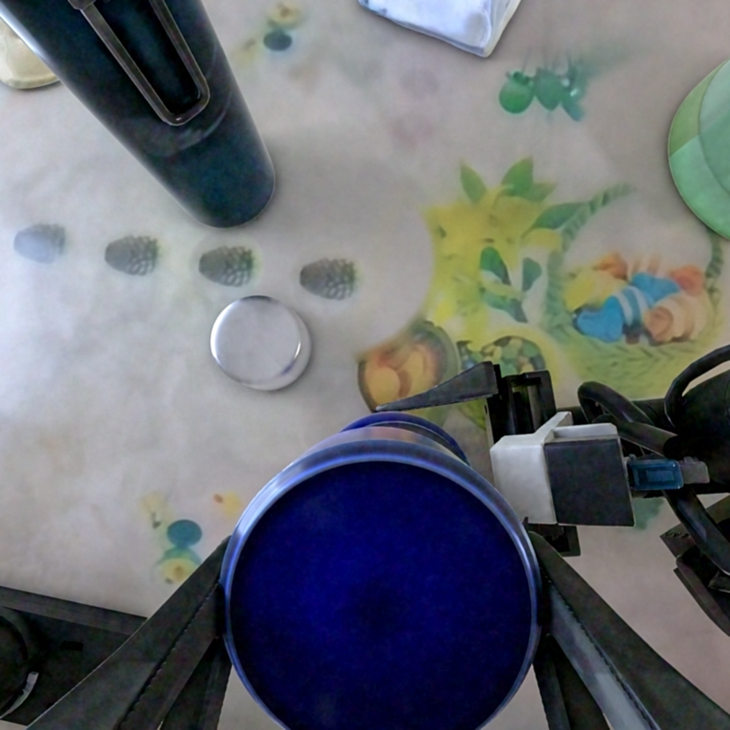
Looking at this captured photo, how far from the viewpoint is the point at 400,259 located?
12.92 inches

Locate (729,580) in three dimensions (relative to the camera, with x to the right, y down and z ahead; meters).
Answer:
(0.163, 0.096, 0.178)

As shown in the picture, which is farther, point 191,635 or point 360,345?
point 360,345

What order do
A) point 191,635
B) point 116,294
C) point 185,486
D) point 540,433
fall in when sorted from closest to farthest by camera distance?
point 191,635, point 540,433, point 185,486, point 116,294

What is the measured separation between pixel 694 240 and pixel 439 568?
0.378m

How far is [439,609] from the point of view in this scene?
0.074 m

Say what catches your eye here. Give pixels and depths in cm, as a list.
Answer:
- dark teal bottle (201,124): 23.0 cm
- silver bottle cap (272,353): 28.7 cm

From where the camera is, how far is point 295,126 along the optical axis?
34.7 centimetres

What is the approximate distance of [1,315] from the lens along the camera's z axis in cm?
33.5

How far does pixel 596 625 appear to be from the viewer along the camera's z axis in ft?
0.212

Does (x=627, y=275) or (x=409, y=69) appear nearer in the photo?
(x=627, y=275)

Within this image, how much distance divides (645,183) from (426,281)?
19.9 centimetres

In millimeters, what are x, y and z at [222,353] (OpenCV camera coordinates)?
(-103, -8, 288)

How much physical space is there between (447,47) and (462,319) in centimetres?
24.6

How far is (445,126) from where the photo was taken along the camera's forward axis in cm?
34.2

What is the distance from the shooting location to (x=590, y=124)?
1.105 feet

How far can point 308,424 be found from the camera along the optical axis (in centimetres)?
31.4

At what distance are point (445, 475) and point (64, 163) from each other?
0.442 meters
